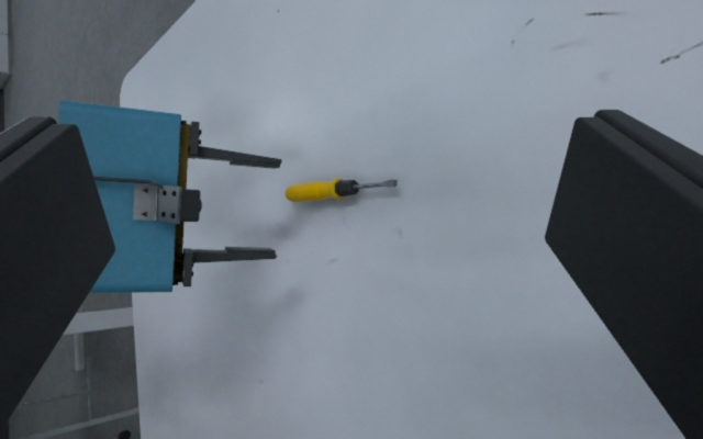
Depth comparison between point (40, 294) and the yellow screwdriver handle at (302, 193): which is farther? The yellow screwdriver handle at (302, 193).
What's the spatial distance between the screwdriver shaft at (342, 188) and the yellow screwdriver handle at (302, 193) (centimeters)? Roughly 5.2 cm.
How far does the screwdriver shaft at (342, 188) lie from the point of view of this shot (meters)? Roughly 0.423 m.
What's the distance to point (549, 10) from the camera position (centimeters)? Roughly 31.4 cm.
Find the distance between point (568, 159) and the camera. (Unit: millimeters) Roughly 74 mm.
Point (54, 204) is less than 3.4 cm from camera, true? No.
